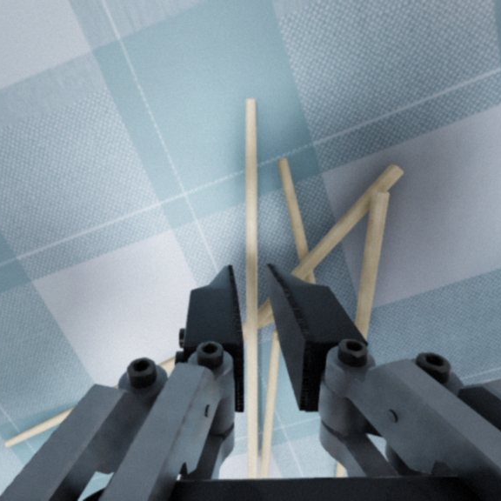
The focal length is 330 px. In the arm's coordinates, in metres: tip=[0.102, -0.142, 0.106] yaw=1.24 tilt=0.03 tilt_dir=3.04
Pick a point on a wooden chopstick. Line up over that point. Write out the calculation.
Wooden chopstick: pixel (252, 218)
Where the gripper would land: (243, 248)
Error right in the picture ≈ 0.004 m
Error up in the picture ≈ 0.016 m
Picture right, in the arm's axes = (cos(yaw), sin(yaw)) = (cos(1.24), sin(1.24)) = (0.325, 0.946)
Picture up, in the arm's axes = (-sin(yaw), cos(yaw)) = (-0.946, 0.325)
Move = error right * picture right + error up * picture up = 0.004 * (0.325, 0.946) + 0.016 * (-0.946, 0.325) = (-0.014, 0.009) m
Goal = tip + move = (0.102, -0.142) + (-0.014, 0.009) = (0.088, -0.133) m
Length of the move = sqrt((-0.014)^2 + 0.009^2) = 0.017 m
Lined up before moving (within 0.02 m)? 0.017 < 0.02, so yes
